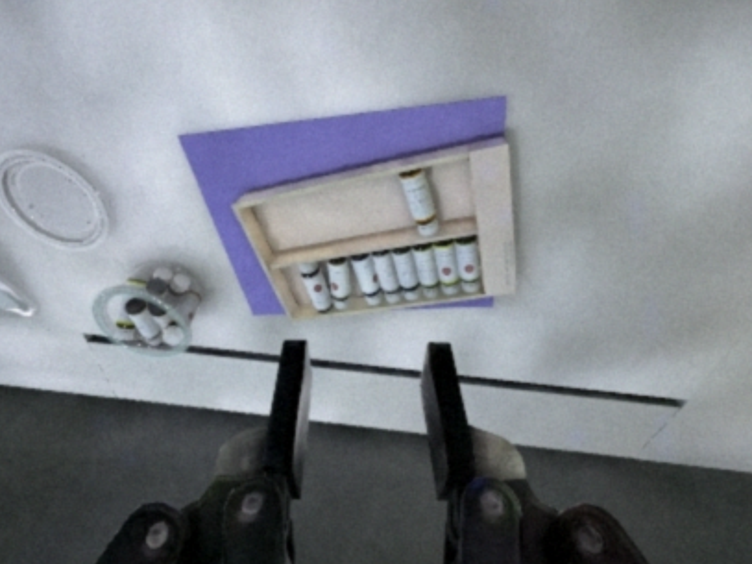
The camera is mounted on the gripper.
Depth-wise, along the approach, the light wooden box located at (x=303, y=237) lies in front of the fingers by 11.5 inches.
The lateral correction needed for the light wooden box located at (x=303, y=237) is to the left.
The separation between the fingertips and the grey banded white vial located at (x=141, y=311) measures 17.3 inches.
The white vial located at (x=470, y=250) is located 13.1 inches from the end effector's fingertips.
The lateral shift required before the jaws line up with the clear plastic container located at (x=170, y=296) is 9.0 inches left.
